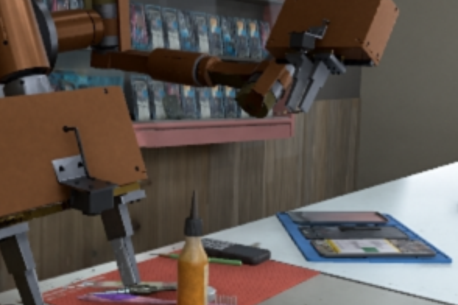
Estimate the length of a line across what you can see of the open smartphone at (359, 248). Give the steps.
True size ≈ 16.3 cm
Endpoints: (313, 248), (429, 248)
Apparent size = 429 - 313 = 116 px
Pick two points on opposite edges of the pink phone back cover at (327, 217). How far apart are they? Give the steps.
True size ≈ 16.0 cm
Endpoints: (290, 217), (384, 217)
Apparent size = 384 - 290 = 94 px
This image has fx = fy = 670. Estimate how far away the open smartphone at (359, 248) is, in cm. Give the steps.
Distance = focal length · true size / apparent size = 670 · 16.3 / 116 = 94.1 cm
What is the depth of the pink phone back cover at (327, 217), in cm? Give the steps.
Distance = focal length · true size / apparent size = 670 · 16.0 / 94 = 114.0 cm
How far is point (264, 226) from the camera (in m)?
1.102
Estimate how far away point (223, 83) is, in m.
1.249
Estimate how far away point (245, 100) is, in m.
1.157
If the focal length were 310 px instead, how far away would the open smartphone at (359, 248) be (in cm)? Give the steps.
Distance = focal length · true size / apparent size = 310 · 16.3 / 116 = 43.6 cm
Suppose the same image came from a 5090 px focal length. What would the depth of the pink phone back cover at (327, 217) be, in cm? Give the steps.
Distance = focal length · true size / apparent size = 5090 · 16.0 / 94 = 866.4 cm
